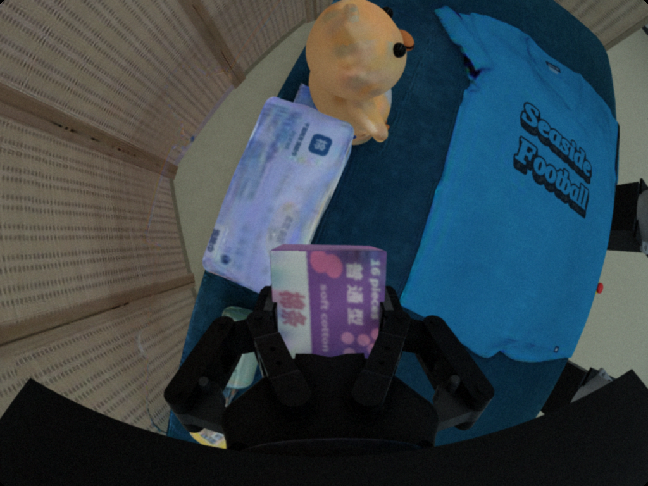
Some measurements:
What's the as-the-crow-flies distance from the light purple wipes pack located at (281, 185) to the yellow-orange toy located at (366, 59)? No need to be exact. 14 centimeters
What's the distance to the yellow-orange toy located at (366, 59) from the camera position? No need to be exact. 18 centimeters
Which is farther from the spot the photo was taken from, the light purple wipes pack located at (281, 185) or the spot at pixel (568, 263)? The spot at pixel (568, 263)
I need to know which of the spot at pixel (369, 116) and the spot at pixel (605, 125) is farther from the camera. The spot at pixel (605, 125)
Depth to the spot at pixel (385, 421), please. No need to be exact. 8 centimeters
